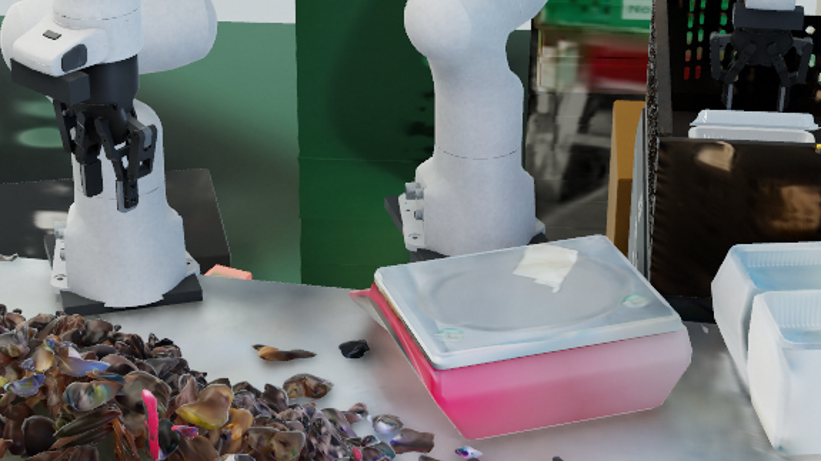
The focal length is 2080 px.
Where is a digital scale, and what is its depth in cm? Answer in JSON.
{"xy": [618, 370], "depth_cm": 229.7}
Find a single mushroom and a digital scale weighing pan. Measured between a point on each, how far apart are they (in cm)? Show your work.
Single mushroom: pixel (219, 394), depth ≈ 208.0 cm
Digital scale weighing pan: pixel (504, 290), depth ≈ 237.2 cm
Offset in the image plane ≈ 32.2 cm
Depth offset = 237.2 - 208.0 = 29.2 cm
Straight-line distance = √(offset in the image plane² + depth offset²) = √(32.2² + 29.2²) = 43.5 cm
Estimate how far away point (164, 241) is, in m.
2.553
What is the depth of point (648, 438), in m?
2.297
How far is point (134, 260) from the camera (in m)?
2.529
